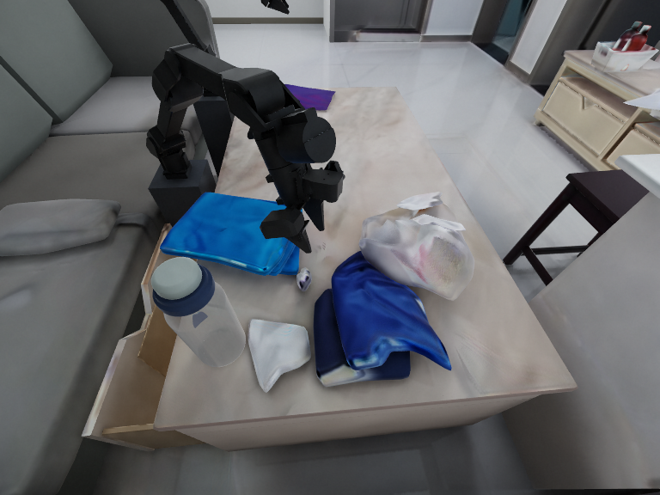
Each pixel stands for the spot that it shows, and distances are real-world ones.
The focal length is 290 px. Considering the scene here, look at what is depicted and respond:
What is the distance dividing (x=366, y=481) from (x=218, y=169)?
1.388 meters

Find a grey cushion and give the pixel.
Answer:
(27,222)

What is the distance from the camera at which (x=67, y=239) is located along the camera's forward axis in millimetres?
728

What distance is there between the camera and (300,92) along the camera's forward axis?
1.221 m

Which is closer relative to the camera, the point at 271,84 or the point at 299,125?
the point at 299,125

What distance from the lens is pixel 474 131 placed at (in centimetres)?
196.5

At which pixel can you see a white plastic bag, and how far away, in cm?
[418,253], 53.0 cm

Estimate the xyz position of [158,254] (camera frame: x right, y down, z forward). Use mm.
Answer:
(-489, 21, 816)

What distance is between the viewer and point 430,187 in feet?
2.752

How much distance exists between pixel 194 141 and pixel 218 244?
3.203 ft

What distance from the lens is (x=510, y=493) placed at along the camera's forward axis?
0.734 metres

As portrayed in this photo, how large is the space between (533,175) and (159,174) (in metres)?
1.858

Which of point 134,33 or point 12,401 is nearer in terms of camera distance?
point 12,401

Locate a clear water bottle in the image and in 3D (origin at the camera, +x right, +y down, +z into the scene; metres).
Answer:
(214, 335), at (-0.167, 0.127, 0.413)

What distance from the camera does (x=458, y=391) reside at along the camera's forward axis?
48.2 centimetres

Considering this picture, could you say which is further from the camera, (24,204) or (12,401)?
(24,204)

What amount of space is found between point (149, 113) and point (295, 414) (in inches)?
57.59

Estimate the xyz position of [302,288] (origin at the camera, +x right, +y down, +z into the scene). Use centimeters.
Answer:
(-5.7, 8.4, 58.6)

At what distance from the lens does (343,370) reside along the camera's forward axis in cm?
46.2

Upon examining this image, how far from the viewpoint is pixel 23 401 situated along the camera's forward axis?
52.4 cm

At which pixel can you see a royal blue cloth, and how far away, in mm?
(381, 312), 493 mm
